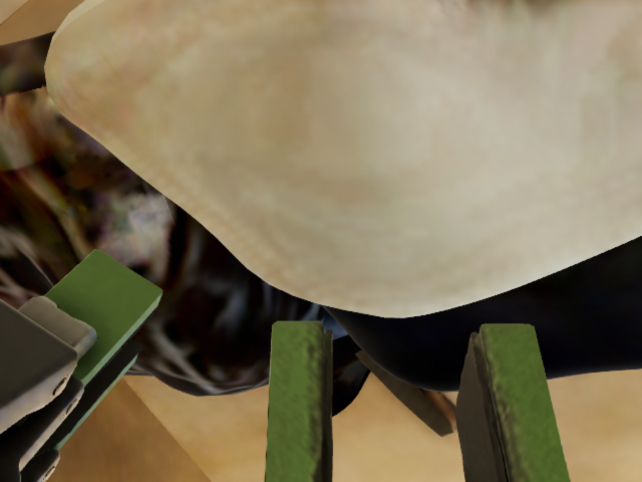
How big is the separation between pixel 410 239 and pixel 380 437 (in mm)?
363

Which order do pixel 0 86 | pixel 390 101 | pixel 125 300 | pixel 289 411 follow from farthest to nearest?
1. pixel 0 86
2. pixel 390 101
3. pixel 125 300
4. pixel 289 411

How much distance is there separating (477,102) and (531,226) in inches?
1.94

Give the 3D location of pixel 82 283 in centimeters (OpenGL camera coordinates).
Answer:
(-6.4, -1.2, -19.4)

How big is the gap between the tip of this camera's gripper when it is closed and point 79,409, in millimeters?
125

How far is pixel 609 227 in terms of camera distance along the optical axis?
0.782 feet

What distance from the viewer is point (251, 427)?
0.62 m

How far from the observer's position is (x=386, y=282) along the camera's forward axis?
10.83 inches

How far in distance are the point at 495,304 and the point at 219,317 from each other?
128 mm

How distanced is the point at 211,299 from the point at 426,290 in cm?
10.8

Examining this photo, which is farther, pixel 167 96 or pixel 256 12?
pixel 167 96

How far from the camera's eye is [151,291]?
0.20 m

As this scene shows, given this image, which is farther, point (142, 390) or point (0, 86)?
point (142, 390)

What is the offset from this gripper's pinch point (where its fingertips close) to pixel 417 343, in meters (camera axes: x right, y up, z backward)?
(0.037, -0.032, -0.251)

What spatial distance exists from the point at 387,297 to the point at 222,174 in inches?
3.13

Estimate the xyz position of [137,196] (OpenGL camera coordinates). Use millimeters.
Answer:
(-76, 18, -296)

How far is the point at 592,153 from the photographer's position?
22.2 cm

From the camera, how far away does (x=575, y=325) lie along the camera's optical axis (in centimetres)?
31.8

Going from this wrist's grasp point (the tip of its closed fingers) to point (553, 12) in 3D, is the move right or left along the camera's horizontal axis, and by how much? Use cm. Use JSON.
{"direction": "right", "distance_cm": 5.6}

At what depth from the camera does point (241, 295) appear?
0.35m

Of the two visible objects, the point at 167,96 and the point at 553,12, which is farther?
the point at 167,96

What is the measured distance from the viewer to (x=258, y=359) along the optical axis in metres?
0.37

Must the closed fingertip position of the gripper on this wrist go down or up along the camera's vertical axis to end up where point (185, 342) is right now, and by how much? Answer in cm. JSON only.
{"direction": "down", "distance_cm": 2.9}

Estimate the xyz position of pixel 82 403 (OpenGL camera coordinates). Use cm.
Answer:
(-6.7, -4.6, -20.3)

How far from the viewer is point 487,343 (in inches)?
3.82

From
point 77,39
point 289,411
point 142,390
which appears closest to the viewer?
point 289,411

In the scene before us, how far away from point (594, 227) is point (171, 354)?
20.6 cm
